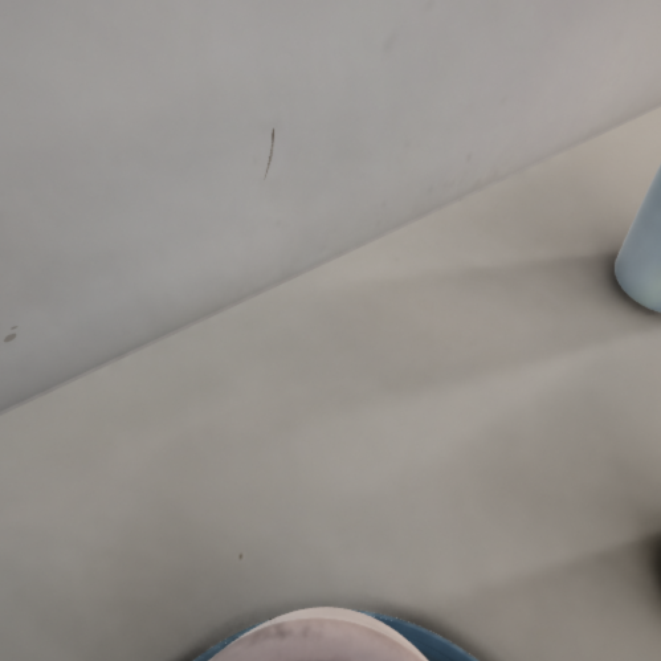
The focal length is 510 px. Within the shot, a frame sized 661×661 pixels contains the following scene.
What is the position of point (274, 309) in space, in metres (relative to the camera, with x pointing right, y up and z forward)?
(-0.033, 0.010, 0.299)

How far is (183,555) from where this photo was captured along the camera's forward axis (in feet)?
0.71

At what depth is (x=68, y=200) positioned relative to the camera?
20.5 centimetres

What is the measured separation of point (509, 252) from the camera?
32.6cm

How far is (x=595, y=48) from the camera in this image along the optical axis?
1.068 ft

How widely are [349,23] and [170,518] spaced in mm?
228

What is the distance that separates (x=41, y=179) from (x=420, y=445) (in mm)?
197

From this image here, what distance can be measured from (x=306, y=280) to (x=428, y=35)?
137mm

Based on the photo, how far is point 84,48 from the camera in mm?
175

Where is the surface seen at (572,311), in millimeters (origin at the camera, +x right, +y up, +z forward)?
(140, 8, 298)

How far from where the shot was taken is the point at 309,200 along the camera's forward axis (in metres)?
0.28

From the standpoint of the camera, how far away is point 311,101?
0.24m

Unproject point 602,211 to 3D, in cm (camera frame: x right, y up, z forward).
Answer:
(18.0, 7.6, 34.9)

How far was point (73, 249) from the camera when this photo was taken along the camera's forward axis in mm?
220

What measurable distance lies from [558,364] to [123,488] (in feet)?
0.77

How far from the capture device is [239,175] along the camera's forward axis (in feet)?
0.80

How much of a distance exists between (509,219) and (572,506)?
19.2 cm
